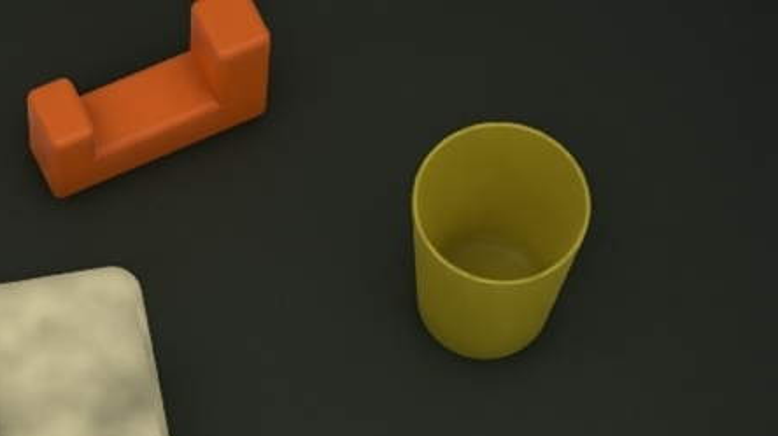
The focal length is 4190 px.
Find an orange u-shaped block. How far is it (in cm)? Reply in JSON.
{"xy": [95, 149], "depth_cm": 177.2}
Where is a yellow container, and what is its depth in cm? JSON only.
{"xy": [488, 177], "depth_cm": 174.1}
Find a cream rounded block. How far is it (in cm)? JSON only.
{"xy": [76, 424], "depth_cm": 163.9}
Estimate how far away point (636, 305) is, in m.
1.783
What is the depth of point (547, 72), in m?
1.823
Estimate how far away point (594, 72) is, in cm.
182.4
